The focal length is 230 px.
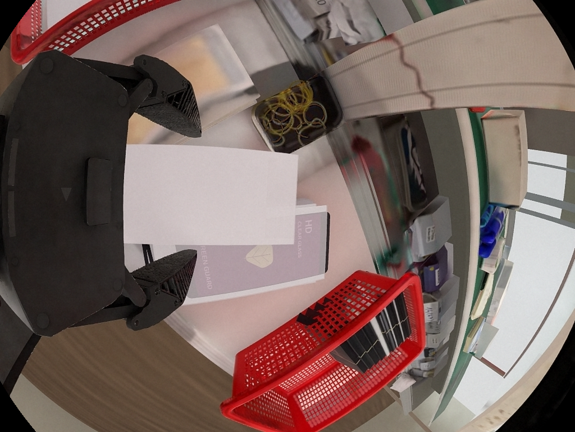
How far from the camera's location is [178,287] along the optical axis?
0.13 metres

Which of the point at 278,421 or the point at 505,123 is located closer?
the point at 505,123

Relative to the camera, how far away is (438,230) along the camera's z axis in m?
0.35

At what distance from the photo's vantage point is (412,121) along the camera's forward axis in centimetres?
30.1

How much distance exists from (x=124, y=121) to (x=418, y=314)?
1.273 feet

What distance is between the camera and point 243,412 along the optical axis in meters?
0.23

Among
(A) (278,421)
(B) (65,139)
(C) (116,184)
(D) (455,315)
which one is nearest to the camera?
(B) (65,139)

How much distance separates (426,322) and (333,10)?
631mm

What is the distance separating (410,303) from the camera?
11.31 inches

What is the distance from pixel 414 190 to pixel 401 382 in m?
0.70

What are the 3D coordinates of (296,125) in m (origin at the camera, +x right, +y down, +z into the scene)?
(0.009, -0.098, 0.235)

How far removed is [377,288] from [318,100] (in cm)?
25.4

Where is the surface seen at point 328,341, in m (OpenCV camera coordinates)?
(0.047, 0.141, 0.228)

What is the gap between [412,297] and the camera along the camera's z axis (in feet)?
0.91

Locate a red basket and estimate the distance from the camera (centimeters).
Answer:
(361, 395), 32.0 centimeters

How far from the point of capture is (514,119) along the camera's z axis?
0.12m

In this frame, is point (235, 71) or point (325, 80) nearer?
point (235, 71)

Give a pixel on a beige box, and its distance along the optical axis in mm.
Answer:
(493, 146), 152 mm

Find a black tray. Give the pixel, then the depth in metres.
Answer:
[323,87], 0.226 metres

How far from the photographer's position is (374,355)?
0.31 m
